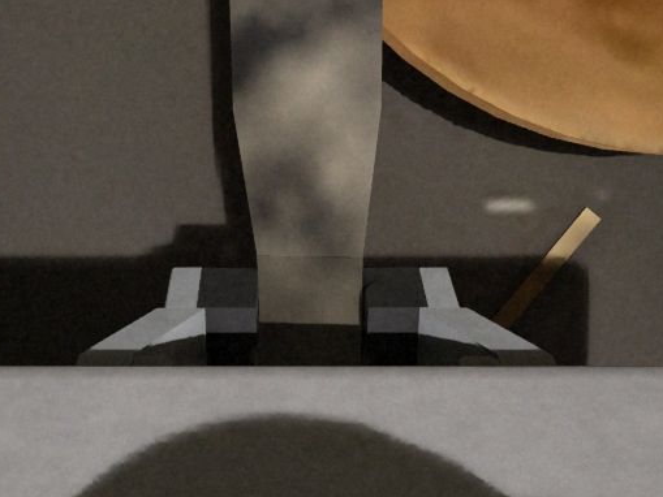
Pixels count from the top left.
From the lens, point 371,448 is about 13.7 centimeters away.
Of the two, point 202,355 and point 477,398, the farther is point 202,355.
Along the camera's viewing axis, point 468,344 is 17.7 centimeters out.
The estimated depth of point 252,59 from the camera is 19.9 centimeters.
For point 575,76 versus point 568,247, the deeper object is point 568,247.
